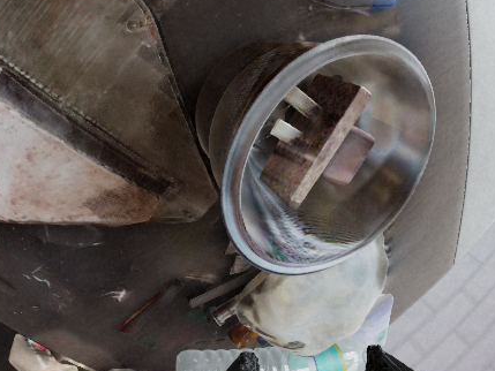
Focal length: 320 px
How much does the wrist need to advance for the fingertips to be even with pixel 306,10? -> 16.4 centimetres
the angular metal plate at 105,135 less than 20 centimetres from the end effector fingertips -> yes
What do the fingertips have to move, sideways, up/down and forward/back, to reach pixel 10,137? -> 16.2 centimetres left, 6.6 centimetres up and 7.0 centimetres forward
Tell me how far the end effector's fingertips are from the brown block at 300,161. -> 10.5 centimetres
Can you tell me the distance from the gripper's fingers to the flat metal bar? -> 22.9 centimetres
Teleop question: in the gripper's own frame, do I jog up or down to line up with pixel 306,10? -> up
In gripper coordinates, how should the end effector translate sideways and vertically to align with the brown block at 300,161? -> 0.2 centimetres right and 4.4 centimetres up
